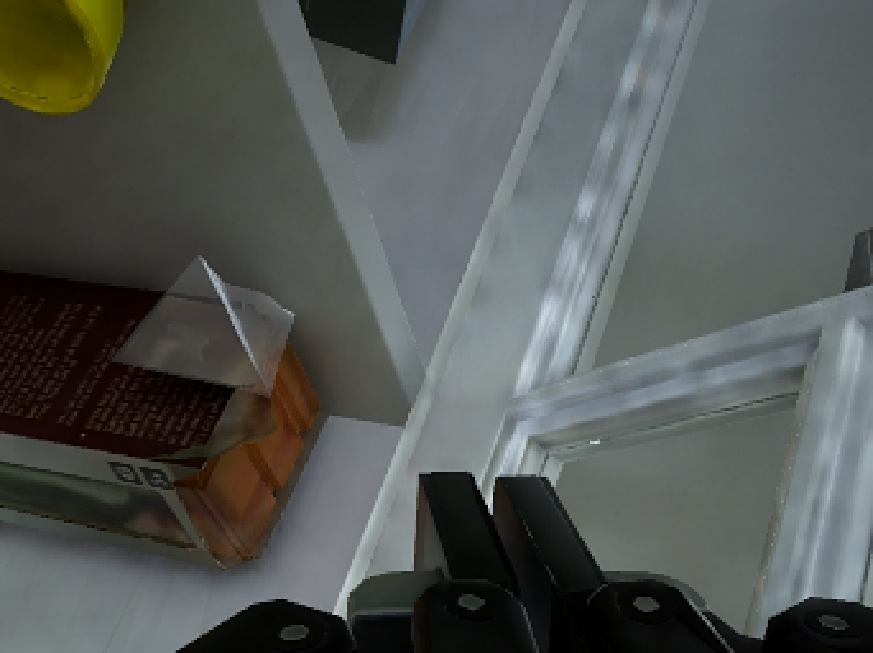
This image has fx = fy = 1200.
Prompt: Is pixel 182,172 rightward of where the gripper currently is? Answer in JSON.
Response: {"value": false}

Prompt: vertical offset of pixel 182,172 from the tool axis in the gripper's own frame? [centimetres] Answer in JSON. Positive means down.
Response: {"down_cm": -1.2}

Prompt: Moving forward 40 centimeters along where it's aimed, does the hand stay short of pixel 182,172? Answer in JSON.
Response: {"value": false}

